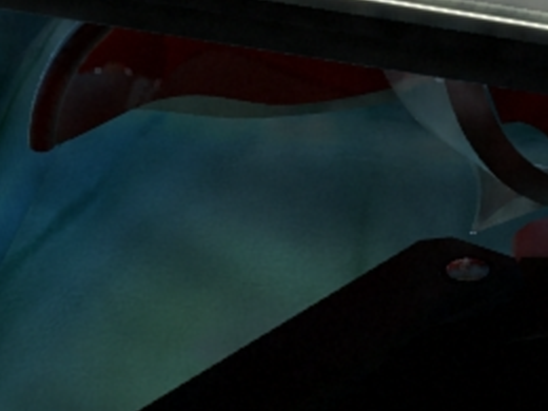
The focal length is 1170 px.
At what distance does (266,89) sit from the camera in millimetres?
224

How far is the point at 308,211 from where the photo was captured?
23.9 centimetres

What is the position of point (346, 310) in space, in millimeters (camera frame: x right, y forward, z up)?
(7, 114, -10)

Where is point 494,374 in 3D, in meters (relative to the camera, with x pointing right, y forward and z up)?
(0.022, 0.117, -0.017)

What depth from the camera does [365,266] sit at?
0.229m

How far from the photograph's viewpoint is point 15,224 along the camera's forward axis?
235mm

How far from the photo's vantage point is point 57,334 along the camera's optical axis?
0.211m

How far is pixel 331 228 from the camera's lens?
23.6cm

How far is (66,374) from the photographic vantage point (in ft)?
0.672

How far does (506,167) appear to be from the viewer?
18.0cm

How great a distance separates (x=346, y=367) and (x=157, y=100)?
10.0 cm

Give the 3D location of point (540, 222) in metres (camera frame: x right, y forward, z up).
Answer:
(0.032, 0.141, -0.002)

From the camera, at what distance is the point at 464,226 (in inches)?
9.42

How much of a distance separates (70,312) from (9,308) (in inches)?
0.50
